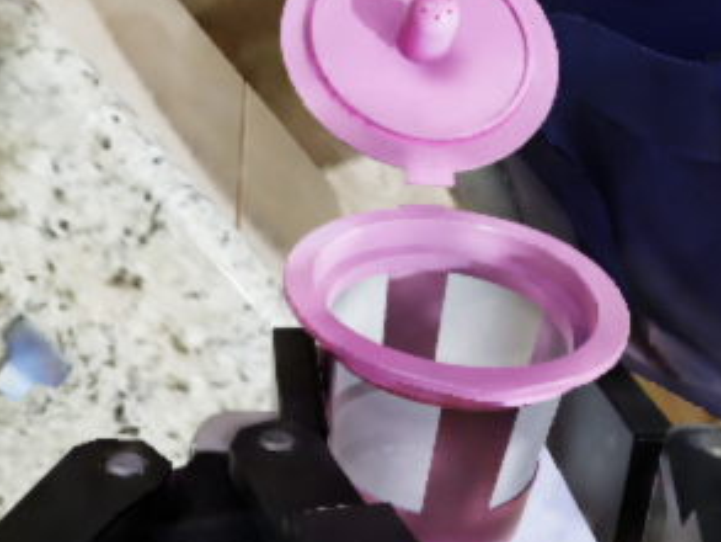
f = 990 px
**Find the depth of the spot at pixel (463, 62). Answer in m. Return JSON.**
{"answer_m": 0.184}

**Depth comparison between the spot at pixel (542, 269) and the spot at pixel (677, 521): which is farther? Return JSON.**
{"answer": "spot at pixel (542, 269)"}

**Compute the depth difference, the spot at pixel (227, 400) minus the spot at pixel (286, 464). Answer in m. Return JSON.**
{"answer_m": 0.324}

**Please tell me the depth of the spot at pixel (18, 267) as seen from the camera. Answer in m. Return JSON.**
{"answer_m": 0.411}

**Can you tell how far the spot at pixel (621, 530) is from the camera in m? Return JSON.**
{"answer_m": 0.141}

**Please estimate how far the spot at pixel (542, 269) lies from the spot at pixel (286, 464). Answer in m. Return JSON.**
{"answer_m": 0.068}

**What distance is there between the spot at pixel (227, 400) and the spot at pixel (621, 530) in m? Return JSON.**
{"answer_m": 0.317}

